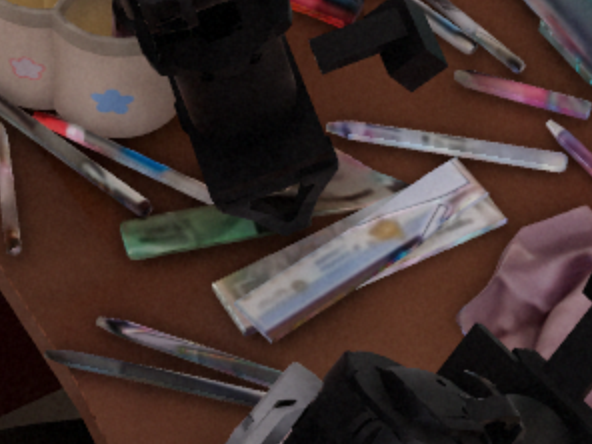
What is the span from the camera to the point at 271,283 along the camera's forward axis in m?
1.24

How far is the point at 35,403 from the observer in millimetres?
2089

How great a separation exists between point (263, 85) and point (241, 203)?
0.248 feet

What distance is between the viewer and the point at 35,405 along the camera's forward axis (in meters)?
2.09

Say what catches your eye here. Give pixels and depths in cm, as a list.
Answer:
- whitish pen (433,141): 130.6 cm

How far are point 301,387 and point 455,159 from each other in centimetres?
48.8

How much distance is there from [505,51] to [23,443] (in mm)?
364

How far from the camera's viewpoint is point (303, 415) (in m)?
0.84

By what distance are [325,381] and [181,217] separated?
0.44m

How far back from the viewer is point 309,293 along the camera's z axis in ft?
4.05

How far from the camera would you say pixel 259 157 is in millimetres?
1162

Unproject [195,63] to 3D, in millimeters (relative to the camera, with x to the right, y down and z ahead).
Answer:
(-49, -77, 1118)

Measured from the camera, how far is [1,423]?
2.07 meters

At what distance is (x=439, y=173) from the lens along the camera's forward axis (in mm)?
1294

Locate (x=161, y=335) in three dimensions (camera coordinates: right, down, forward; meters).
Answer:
(-0.071, 0.059, 1.209)
